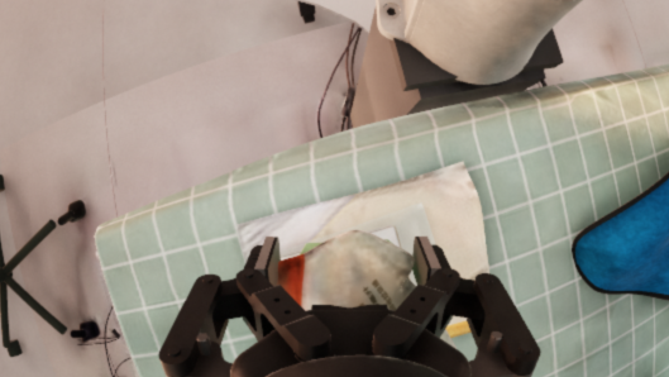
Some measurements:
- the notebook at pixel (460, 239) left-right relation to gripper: right
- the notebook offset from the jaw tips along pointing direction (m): 0.096
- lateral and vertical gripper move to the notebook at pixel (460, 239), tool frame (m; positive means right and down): (0.102, 0.046)
